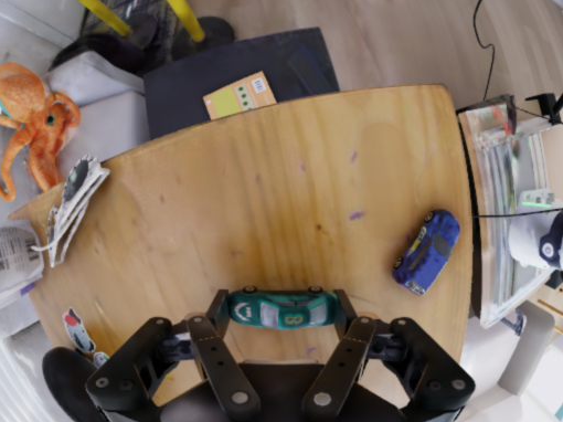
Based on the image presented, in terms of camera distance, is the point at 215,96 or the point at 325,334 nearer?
the point at 325,334

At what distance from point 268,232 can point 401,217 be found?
0.319 ft

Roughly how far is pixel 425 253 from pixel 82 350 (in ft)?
1.199

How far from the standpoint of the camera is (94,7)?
24.08 inches

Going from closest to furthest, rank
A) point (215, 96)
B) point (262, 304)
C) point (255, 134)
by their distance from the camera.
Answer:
1. point (262, 304)
2. point (255, 134)
3. point (215, 96)

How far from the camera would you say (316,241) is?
169mm

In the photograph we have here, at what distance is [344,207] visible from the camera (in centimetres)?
16.6

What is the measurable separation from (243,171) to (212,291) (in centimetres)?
9.2

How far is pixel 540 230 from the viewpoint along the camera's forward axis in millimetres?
291

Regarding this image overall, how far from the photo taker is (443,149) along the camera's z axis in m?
0.159

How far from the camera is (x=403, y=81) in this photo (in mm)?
1021

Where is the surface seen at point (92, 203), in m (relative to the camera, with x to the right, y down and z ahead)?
(-0.162, -0.006, 0.167)

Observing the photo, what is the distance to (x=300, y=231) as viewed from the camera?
0.168 m

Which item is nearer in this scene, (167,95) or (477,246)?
(477,246)

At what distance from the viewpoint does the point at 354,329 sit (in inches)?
3.99

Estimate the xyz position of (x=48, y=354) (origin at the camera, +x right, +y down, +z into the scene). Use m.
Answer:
(-0.258, 0.158, 0.149)

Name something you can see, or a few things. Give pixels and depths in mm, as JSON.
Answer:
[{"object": "white sunglasses", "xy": [78, 176], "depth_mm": 151}, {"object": "blue toy car", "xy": [411, 266], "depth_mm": 151}, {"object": "teal toy car", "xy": [248, 306], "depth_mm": 141}]

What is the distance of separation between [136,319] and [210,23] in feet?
4.291
